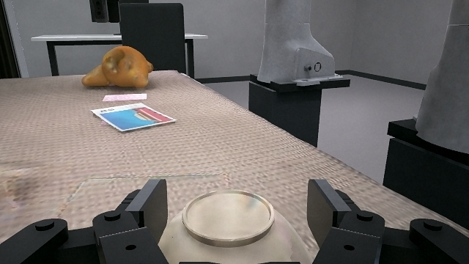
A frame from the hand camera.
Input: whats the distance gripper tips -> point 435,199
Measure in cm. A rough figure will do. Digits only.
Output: 37
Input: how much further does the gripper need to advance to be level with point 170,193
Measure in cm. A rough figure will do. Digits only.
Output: 16
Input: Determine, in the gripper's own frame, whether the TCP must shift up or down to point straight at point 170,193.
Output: down
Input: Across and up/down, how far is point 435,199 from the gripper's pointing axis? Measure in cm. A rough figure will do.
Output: 25 to the right; 10 down
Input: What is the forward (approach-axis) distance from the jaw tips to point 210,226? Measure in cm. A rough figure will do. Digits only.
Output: 1
